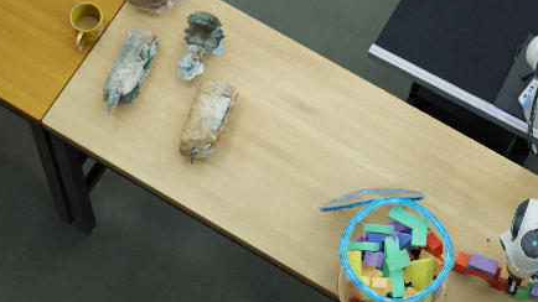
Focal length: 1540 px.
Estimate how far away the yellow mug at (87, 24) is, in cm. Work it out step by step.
Physical size: about 11.2 cm
Opposite edges: (83, 2), (91, 40)
Apparent size = sqrt((91 - 83)^2 + (40 - 2)^2) = 39 px
Distance = focal length * physical size / apparent size = 1540 * 11.2 / 39 = 442.3 cm
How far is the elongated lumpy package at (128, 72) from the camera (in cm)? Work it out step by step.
Physical size: about 9.6 cm
Opposite edges: (112, 65), (143, 79)
Apparent size = sqrt((143 - 112)^2 + (79 - 65)^2) = 34 px
Distance = focal length * physical size / apparent size = 1540 * 9.6 / 34 = 434.8 cm
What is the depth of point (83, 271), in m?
5.262
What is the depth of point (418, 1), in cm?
462.2
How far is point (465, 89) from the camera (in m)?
4.523
